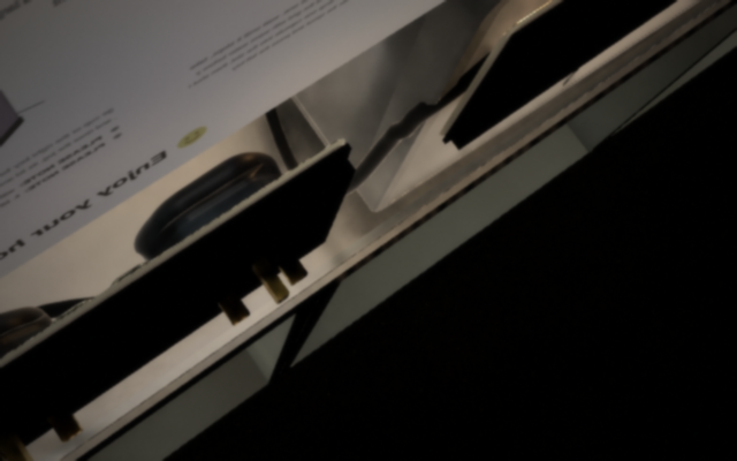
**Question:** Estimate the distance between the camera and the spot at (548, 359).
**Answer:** 140.2 centimeters

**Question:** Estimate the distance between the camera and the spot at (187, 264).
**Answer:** 21.2 centimeters

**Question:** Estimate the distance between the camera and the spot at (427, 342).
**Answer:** 138.1 centimeters

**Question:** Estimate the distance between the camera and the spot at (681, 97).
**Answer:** 155.2 centimeters

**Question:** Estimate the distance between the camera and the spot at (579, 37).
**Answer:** 26.9 centimeters

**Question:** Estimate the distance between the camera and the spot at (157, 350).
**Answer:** 27.4 centimeters

